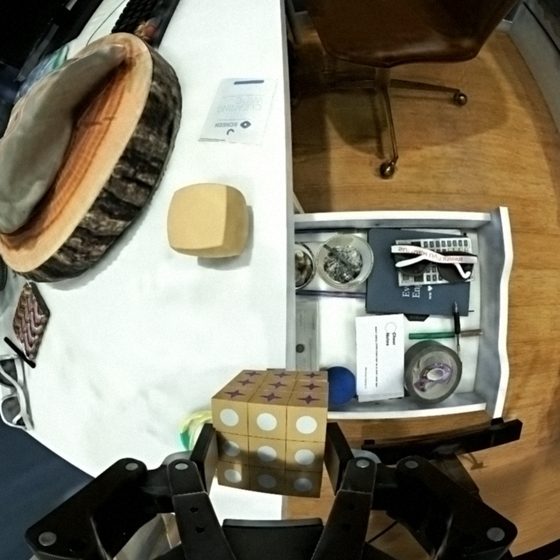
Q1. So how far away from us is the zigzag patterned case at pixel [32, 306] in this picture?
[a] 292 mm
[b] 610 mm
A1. [a]

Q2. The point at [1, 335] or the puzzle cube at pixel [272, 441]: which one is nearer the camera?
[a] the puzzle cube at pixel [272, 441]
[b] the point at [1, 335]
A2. [a]

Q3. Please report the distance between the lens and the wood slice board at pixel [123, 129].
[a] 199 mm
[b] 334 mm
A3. [a]

